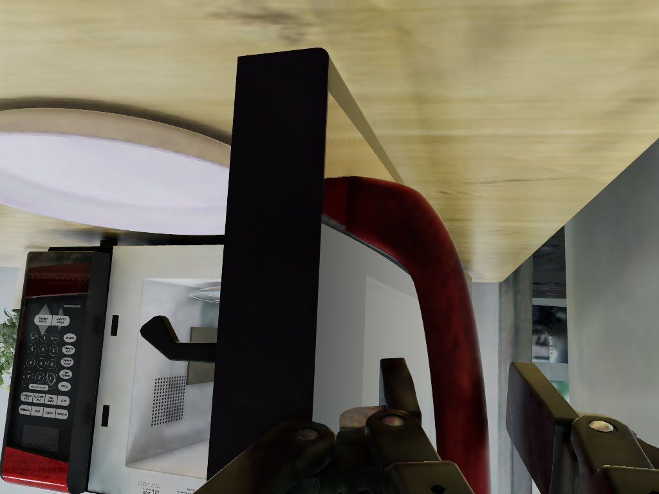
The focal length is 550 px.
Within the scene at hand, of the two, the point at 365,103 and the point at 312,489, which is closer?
the point at 312,489

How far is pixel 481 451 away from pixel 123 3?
207mm

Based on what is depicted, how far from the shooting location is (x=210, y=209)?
515 millimetres

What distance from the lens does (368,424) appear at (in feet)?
0.38

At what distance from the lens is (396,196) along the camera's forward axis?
166mm

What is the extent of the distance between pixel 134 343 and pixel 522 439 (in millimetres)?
551

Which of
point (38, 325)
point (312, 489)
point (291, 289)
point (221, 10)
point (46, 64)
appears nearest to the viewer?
point (312, 489)

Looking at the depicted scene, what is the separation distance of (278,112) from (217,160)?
18.9 centimetres

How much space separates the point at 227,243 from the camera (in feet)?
0.49

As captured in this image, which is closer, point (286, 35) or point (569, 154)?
point (286, 35)

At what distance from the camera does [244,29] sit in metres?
0.23

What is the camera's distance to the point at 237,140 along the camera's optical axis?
0.15 m

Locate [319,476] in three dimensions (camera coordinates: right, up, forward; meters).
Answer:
(-0.002, -0.046, 0.109)

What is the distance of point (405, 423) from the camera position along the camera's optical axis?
11.6cm

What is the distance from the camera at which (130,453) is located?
2.002 ft

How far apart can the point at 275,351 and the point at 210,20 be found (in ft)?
0.50

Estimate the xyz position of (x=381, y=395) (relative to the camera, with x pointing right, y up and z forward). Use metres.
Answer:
(0.014, -0.041, 0.153)
